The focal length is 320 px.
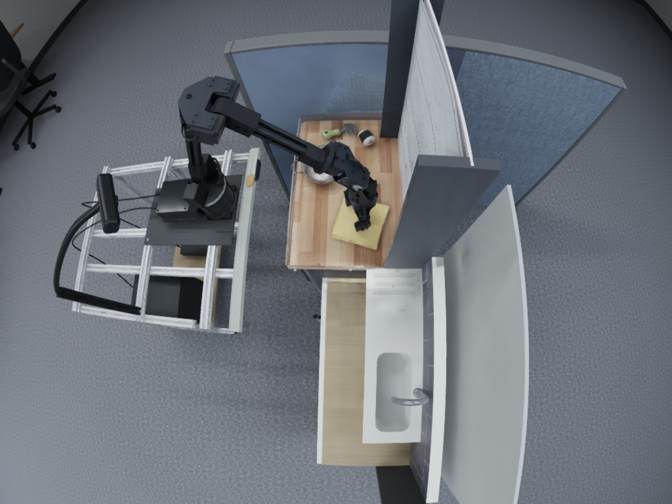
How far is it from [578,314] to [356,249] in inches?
47.44

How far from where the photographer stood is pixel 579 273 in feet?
4.00

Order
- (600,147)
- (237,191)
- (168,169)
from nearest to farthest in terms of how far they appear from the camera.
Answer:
1. (237,191)
2. (168,169)
3. (600,147)

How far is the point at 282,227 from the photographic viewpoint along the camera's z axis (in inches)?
53.80

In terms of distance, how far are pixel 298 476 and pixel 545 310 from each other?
1250 mm

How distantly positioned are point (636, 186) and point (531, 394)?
1.43m

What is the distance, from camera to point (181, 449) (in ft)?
3.65

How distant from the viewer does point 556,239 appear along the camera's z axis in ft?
4.18

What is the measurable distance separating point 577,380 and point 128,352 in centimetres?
206.4

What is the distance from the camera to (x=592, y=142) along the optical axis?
1417 mm

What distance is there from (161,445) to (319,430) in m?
0.96

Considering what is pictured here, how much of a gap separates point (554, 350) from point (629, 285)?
2.027 feet

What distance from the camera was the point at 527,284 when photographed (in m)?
1.23

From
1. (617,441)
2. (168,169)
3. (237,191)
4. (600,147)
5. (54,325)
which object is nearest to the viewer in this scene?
(237,191)

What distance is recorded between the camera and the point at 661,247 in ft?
3.97

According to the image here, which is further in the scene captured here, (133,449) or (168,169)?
(133,449)

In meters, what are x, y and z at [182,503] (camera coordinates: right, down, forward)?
(-0.695, 1.139, 1.033)

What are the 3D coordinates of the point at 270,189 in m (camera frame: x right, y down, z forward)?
(-0.299, -0.284, 1.423)

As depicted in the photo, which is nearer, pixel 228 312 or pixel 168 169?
pixel 168 169

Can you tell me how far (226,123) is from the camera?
1.342 ft

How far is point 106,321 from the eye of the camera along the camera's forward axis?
4.237 ft

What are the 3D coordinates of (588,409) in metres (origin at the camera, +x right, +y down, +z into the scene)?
(1.166, 0.728, 1.036)

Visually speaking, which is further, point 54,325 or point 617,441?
point 54,325
